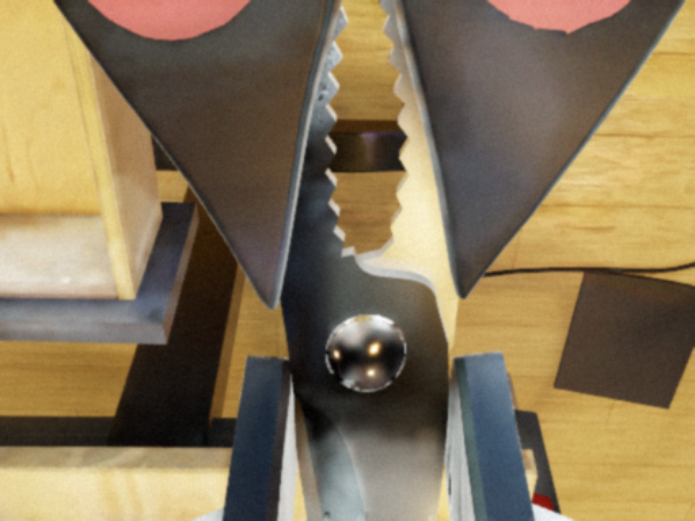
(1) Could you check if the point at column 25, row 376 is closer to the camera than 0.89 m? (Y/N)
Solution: N.
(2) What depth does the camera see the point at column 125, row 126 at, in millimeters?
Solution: The depth is 531 mm.
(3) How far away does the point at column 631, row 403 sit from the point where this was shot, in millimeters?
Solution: The depth is 1642 mm.
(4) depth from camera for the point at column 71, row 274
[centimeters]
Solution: Approximately 56.6 cm.
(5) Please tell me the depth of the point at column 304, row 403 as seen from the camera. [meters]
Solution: That's 0.116 m.
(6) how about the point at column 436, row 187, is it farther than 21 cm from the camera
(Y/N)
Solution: N.
